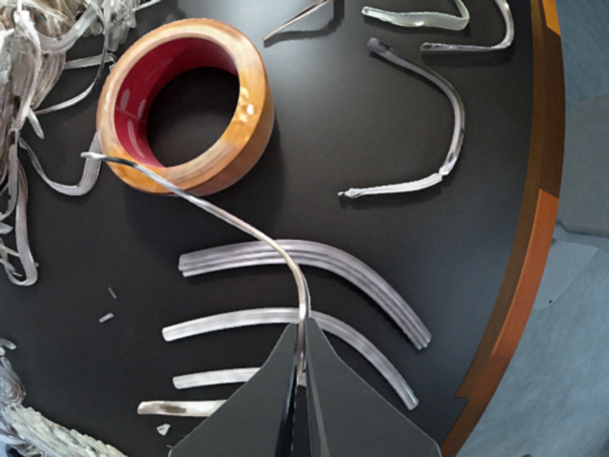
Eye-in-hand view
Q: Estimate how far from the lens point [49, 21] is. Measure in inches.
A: About 4.7 in.
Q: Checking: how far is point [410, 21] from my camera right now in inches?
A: About 6.3 in.
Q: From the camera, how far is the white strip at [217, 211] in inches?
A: About 4.1 in.
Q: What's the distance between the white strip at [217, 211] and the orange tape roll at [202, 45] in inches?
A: About 4.2 in.
